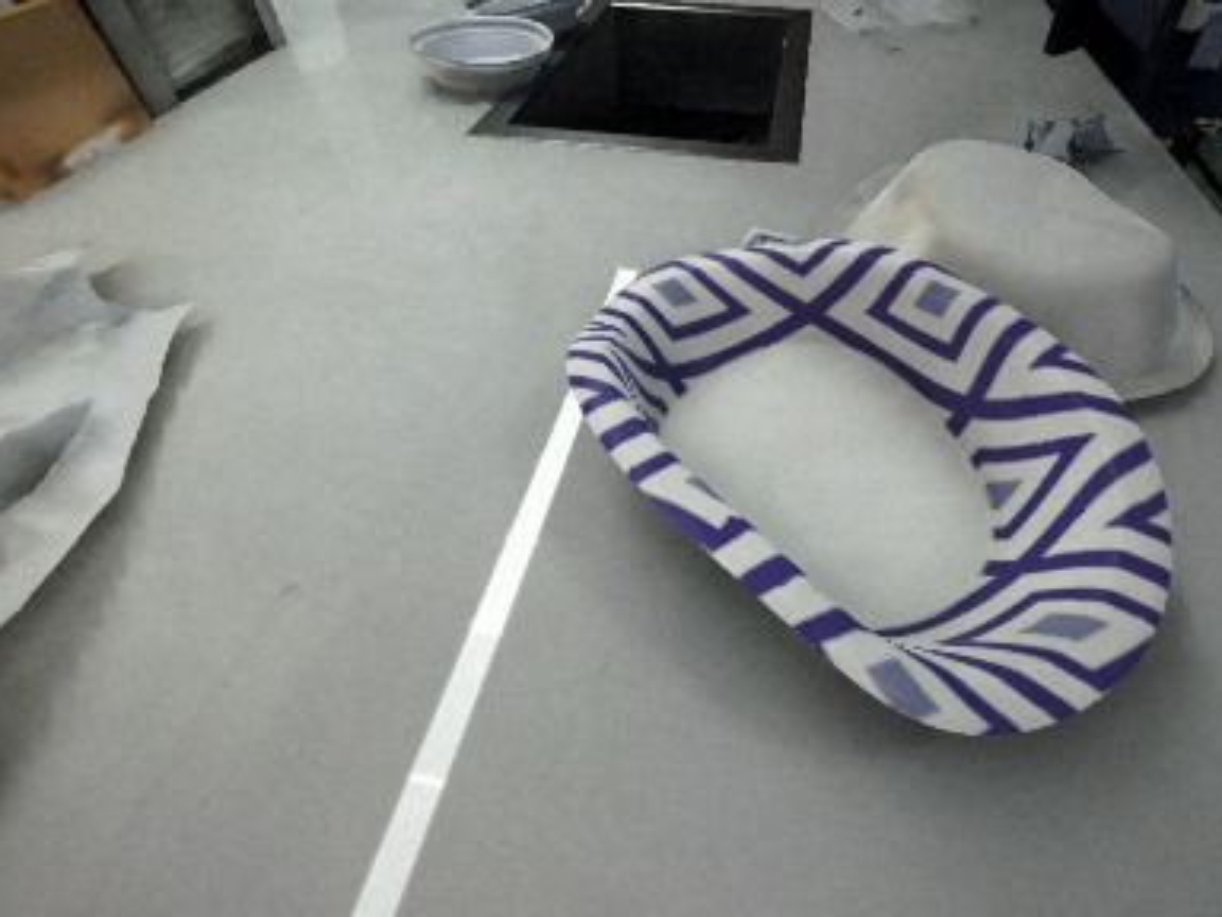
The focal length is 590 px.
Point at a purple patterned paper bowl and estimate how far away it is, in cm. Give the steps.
Location: (863, 526)
Edges: (676, 261), (1132, 668)
Apparent size = sqrt((1132 - 676)^2 + (668 - 261)^2) = 611 px
Actual size ≈ 16.9 cm
Depth = focal length * actual size / apparent size = 590 * 16.9 / 611 = 16.3 cm
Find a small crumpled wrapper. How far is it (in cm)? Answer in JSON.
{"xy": [1089, 141], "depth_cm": 31.3}
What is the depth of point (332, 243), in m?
0.26
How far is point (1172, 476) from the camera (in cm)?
18.4
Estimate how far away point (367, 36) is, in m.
0.45
